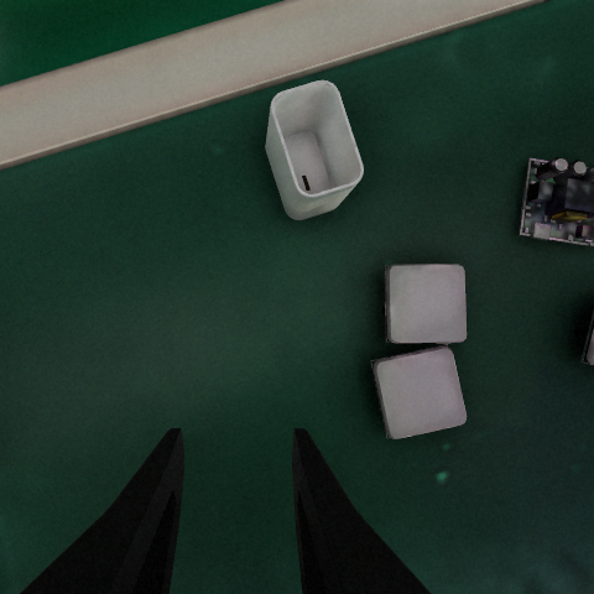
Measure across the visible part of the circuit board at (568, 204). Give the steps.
True size ≈ 3.9 cm
Edge pixels: (563, 242), (574, 161)
Size in the image = √((574 - 563)² + (242 - 161)²) = 82 px
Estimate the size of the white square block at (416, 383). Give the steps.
True size ≈ 3.7 cm
Edge pixels: (409, 351), (427, 432)
Size in the image = √((427 - 409)² + (432 - 351)²) = 83 px
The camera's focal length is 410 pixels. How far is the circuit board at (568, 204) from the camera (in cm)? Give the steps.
Distance = focal length × true size / size in the image = 410 × 3.9 / 82 = 19.5 cm
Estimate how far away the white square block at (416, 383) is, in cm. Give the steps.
Distance = focal length × true size / size in the image = 410 × 3.7 / 83 = 18.3 cm
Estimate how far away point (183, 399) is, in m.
0.201
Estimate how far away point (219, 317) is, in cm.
20.3
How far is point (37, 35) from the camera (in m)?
0.207
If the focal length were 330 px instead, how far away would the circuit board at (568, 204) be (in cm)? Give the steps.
Distance = focal length × true size / size in the image = 330 × 3.9 / 82 = 15.7 cm
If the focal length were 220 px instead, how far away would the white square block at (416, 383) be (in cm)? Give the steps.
Distance = focal length × true size / size in the image = 220 × 3.7 / 83 = 9.8 cm
